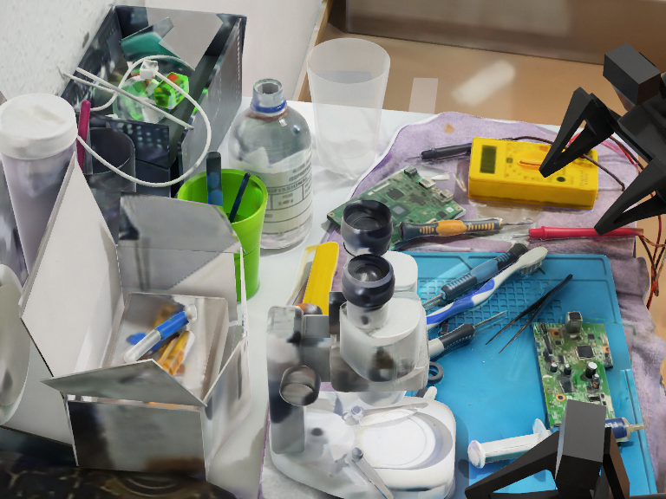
- Which is the far one, the white stereo microscope at column 342, row 450 or the clear drinking cup at column 337, row 86?
- the clear drinking cup
- Say the depth of the open cardboard box at column 175, row 231. Round it.
- about 1.12 m
- In terms of depth, which comes first from the camera: the spot at pixel column 175, row 369 or the spot at pixel column 62, row 16?
- the spot at pixel column 175, row 369
- If I'm looking through this camera, how far away is the spot at pixel column 284, row 201? Round it.
- about 1.22 m
- Can you tell how far the spot at pixel column 123, row 393 is from the camera? Round it.
- about 0.99 m
- The spot at pixel column 512, row 255 is how far from the camera? Round it.
- about 1.22 m
- Estimate, in the real 3D scene, the distance from the white stereo microscope at column 342, row 450 to the spot at pixel column 175, row 369. Round it.
- about 0.15 m
- Which is closer: the spot at pixel column 227, row 230, the spot at pixel column 434, row 82?
- the spot at pixel column 227, row 230
